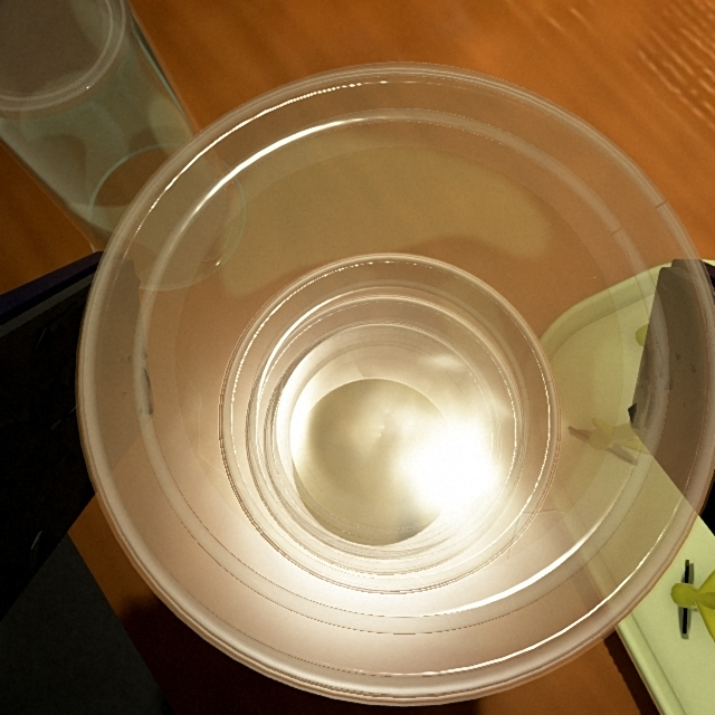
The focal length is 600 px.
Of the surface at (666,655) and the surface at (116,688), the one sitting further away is the surface at (116,688).
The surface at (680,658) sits 28.3 centimetres from the camera.
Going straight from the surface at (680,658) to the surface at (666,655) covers 0.6 centimetres.
